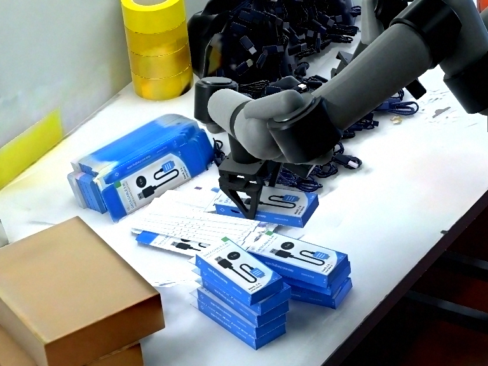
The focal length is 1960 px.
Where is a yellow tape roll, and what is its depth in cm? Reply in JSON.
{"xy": [167, 87], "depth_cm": 374.5}
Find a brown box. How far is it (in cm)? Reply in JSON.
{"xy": [72, 293], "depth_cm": 302.8}
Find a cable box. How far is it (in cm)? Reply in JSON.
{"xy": [272, 249], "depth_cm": 315.3}
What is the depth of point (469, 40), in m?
2.68
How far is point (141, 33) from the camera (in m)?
3.69
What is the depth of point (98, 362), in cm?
299.8
